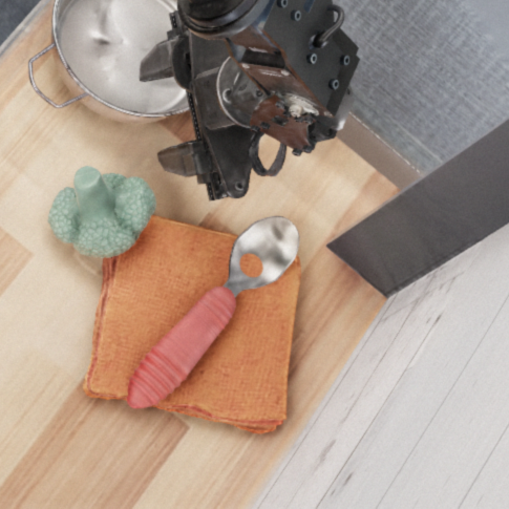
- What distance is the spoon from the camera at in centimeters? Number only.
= 103.4
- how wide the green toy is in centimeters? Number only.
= 4.8
